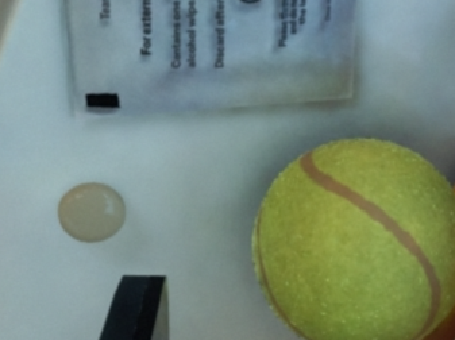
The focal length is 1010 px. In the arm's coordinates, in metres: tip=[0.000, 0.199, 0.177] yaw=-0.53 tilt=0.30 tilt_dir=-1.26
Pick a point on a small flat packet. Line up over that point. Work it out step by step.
Small flat packet: at (284, 29)
Where the gripper would land: (265, 14)
Error right in the picture ≈ 0.005 m
Error up in the picture ≈ -0.005 m
Picture right, in the arm's axes = (cos(yaw), sin(yaw)) = (cos(-0.53), sin(-0.53)) = (0.863, -0.506)
Picture up, in the arm's axes = (-sin(yaw), cos(yaw)) = (0.506, 0.863)
Move = error right * picture right + error up * picture up = 0.005 * (0.863, -0.506) + (-0.005) * (0.506, 0.863) = (0.002, -0.007) m
Target = tip + move = (0.000, 0.199) + (0.002, -0.007) = (0.002, 0.192) m
Distance to move = sqrt(0.002^2 + (-0.007)^2) = 0.007 m
Lined up already (within 0.02 m)? 0.007 < 0.02, so yes
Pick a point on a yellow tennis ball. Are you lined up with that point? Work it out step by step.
Yellow tennis ball: at (346, 242)
Where the gripper would land: (265, 14)
Error right in the picture ≈ 0.012 m
Error up in the picture ≈ -0.044 m
Picture right, in the arm's axes = (cos(yaw), sin(yaw)) = (cos(-0.53), sin(-0.53)) = (0.863, -0.506)
Picture up, in the arm's axes = (-sin(yaw), cos(yaw)) = (0.506, 0.863)
Move = error right * picture right + error up * picture up = 0.012 * (0.863, -0.506) + (-0.044) * (0.506, 0.863) = (-0.012, -0.044) m
Target = tip + move = (0.000, 0.199) + (-0.012, -0.044) = (-0.012, 0.155) m
Distance to move = sqrt((-0.012)^2 + (-0.044)^2) = 0.046 m
Lined up (within 0.02 m)? 0.046 >= 0.02, so no
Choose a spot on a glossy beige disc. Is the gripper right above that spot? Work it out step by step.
Glossy beige disc: at (84, 204)
Where the gripper would land: (265, 14)
Error right in the picture ≈ -0.053 m
Error up in the picture ≈ -0.053 m
Picture right, in the arm's axes = (cos(yaw), sin(yaw)) = (cos(-0.53), sin(-0.53)) = (0.863, -0.506)
Picture up, in the arm's axes = (-sin(yaw), cos(yaw)) = (0.506, 0.863)
Move = error right * picture right + error up * picture up = -0.053 * (0.863, -0.506) + (-0.053) * (0.506, 0.863) = (-0.073, -0.019) m
Target = tip + move = (0.000, 0.199) + (-0.073, -0.019) = (-0.073, 0.180) m
Distance to move = sqrt((-0.073)^2 + (-0.019)^2) = 0.075 m
Lined up (within 0.02 m)? 0.075 >= 0.02, so no
